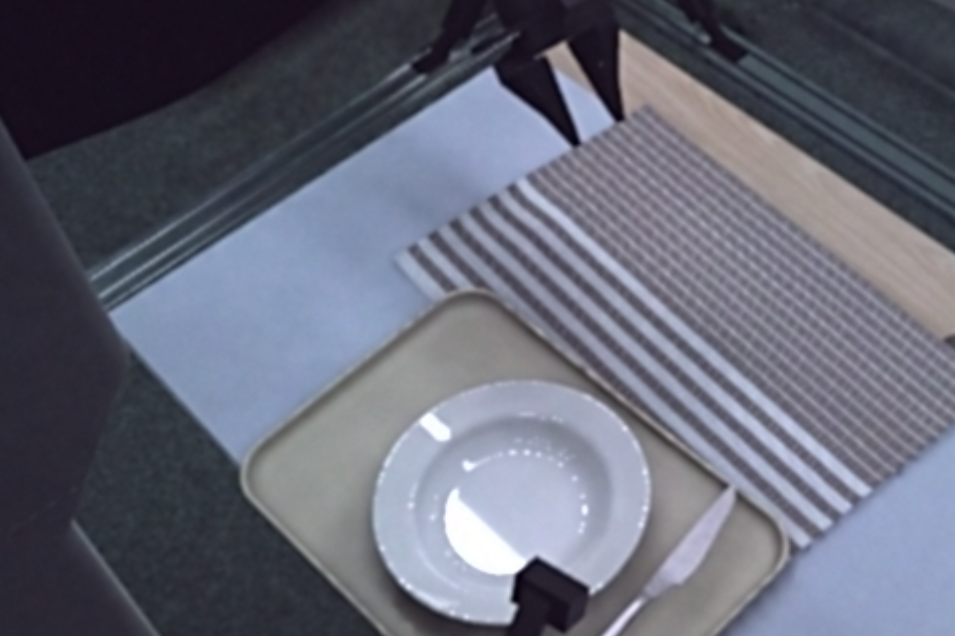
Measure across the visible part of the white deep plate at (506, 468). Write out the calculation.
Physical size ≈ 21.2 cm
Edge pixels: (377, 545), (643, 454)
Apparent size = √((643 - 377)² + (545 - 454)²) = 281 px
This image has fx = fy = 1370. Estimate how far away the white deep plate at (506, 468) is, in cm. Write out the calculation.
Depth = focal length · physical size / apparent size = 1370 · 21.2 / 281 = 103.4 cm
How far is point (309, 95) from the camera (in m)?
2.373
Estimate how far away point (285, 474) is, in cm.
110.0
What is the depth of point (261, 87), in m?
2.390
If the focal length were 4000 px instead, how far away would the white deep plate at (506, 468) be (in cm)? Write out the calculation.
Depth = focal length · physical size / apparent size = 4000 · 21.2 / 281 = 301.8 cm
